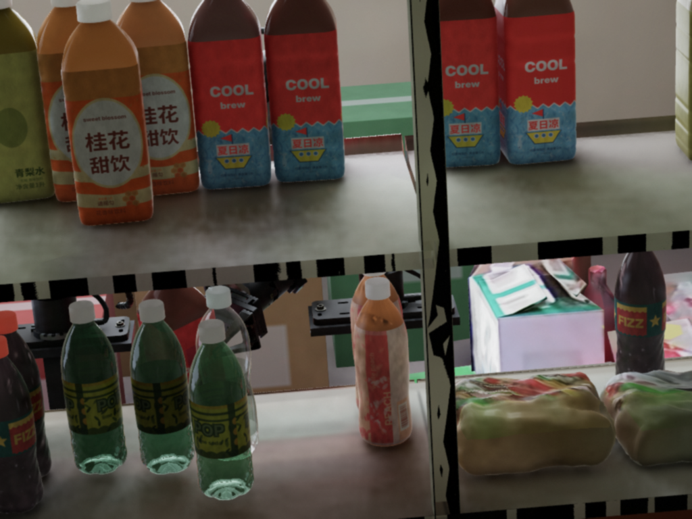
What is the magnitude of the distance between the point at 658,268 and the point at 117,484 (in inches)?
28.12

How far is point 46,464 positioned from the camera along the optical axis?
2.019 m

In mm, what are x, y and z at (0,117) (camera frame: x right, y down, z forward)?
(-403, -166, 1967)

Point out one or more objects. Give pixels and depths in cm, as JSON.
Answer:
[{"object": "peach drink bottle", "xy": [383, 357], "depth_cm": 199.7}, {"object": "green soda bottle", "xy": [152, 392], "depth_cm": 196.7}, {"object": "big red drink bottle", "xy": [297, 100], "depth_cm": 197.5}]

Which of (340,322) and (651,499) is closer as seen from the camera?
(651,499)

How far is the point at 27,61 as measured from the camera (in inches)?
76.80

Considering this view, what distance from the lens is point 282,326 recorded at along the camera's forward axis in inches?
150.84

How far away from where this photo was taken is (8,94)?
77.17 inches

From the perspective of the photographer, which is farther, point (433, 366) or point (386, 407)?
point (386, 407)

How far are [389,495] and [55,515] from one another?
385 mm

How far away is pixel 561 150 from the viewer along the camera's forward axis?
6.627ft

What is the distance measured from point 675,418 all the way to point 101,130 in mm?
734

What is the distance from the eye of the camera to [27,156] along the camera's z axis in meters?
1.989

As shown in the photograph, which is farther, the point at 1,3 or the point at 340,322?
the point at 340,322

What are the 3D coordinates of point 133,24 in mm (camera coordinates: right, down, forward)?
(-243, -269, 1932)

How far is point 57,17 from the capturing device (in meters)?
1.938

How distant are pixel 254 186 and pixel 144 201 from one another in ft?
0.515

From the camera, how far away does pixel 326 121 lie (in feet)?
6.511
